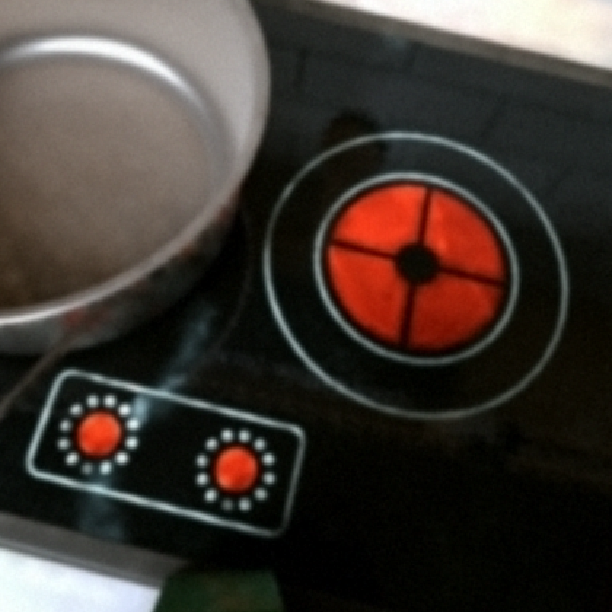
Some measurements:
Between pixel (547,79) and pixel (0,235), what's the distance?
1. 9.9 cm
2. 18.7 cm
2. 18.7 cm
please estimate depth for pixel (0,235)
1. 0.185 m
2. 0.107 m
1. 0.185 m
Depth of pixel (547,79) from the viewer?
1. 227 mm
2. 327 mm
1. 227 mm
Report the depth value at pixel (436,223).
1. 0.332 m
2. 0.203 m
2. 0.203 m
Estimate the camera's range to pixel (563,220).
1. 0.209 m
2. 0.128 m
1. 0.209 m
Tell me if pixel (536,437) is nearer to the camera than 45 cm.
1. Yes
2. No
1. Yes
